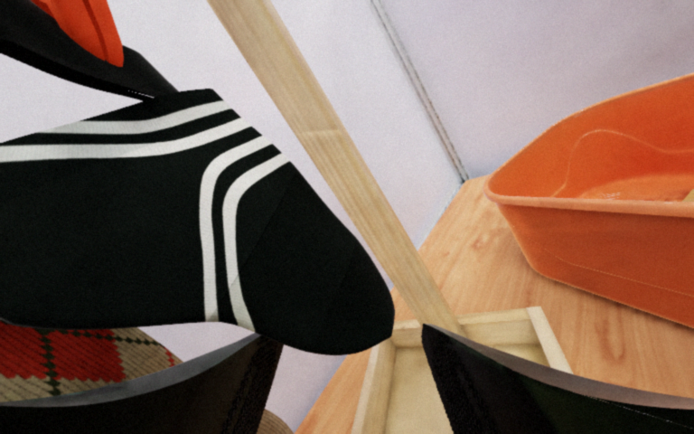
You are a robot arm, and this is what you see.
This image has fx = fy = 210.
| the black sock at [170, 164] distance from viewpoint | 3.0 in |
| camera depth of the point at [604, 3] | 17.3 in |
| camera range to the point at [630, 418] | 1.3 in |
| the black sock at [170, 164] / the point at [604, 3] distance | 32.4 in |
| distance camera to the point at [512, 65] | 22.7 in |
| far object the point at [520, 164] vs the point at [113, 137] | the point at [520, 164] |
